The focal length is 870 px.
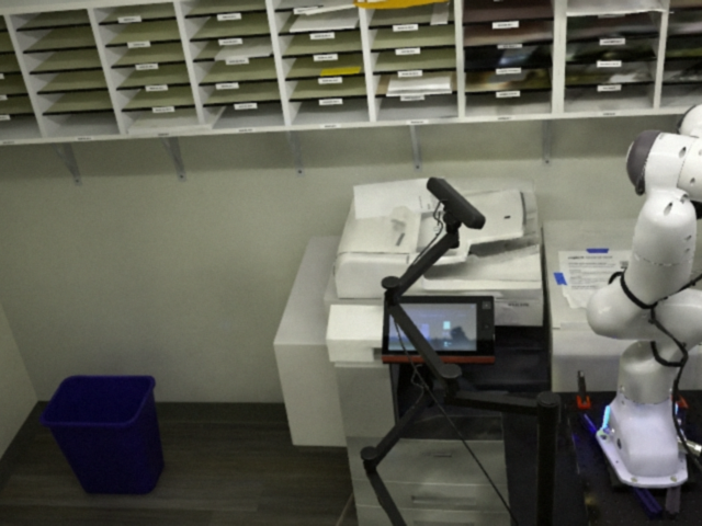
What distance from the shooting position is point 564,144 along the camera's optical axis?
2726mm

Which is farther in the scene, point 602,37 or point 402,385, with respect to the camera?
point 402,385

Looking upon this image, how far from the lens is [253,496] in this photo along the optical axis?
319.1 centimetres

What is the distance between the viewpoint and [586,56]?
2318mm

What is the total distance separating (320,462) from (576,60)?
1778 mm

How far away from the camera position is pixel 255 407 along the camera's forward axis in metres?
3.494

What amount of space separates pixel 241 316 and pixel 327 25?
1.296m

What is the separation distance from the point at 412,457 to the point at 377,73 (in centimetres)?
107.1

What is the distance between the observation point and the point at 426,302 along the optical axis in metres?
2.290

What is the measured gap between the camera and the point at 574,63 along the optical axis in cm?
228.6

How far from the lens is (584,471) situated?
1.903 meters

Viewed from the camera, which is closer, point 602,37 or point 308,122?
point 602,37

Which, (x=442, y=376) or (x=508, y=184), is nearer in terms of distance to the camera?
(x=442, y=376)

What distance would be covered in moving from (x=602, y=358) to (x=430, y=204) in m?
0.659

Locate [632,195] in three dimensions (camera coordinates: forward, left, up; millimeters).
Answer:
(2789, -896, 215)

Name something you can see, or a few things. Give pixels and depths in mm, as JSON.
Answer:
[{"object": "waste bin", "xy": [112, 437], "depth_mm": 3080}, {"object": "paper", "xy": [373, 206], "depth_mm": 2537}]

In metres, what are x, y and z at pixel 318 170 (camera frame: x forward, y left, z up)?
(2.890, 0.107, 0.307)

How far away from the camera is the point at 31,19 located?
2.525m
